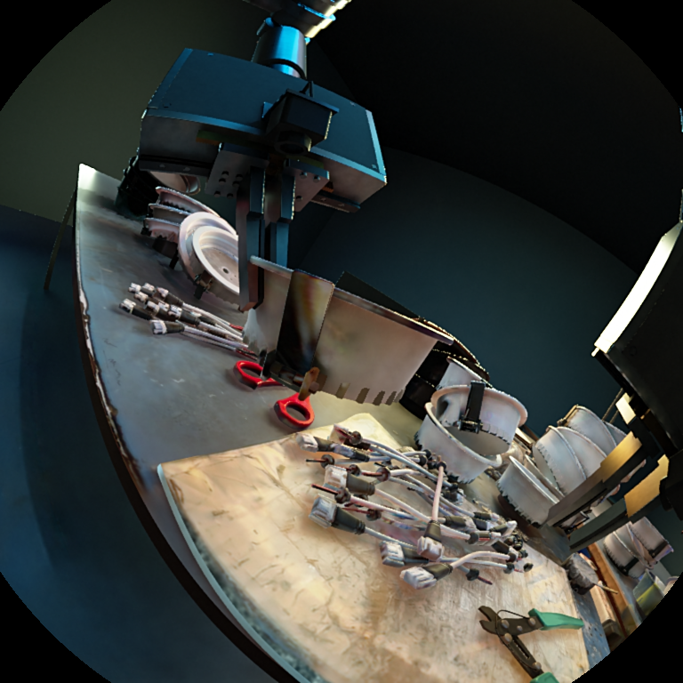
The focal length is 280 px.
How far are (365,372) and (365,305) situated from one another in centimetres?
3.2

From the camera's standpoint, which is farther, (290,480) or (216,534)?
(290,480)

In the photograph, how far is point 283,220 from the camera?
130 mm

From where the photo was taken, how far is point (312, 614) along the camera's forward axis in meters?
0.076

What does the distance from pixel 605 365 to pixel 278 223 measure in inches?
7.38

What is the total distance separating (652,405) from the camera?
6.9 centimetres

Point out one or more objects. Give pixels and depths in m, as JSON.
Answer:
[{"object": "white round container", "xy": [372, 363], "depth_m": 0.118}, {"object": "white wire", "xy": [341, 519], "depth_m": 0.130}]

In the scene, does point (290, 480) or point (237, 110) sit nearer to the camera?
point (237, 110)

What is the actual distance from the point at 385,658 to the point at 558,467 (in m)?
0.398

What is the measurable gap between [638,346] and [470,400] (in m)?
0.200

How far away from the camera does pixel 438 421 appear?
0.976ft

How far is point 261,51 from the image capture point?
0.442 ft

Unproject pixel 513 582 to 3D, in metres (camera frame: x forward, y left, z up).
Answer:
(0.139, -0.139, -0.194)

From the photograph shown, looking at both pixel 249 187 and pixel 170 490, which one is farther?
pixel 249 187

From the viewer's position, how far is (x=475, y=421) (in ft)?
0.841

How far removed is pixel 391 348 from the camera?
0.385 ft

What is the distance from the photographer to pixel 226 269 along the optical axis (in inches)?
15.12

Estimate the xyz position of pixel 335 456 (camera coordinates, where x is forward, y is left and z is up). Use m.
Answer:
(0.202, 0.004, -0.087)
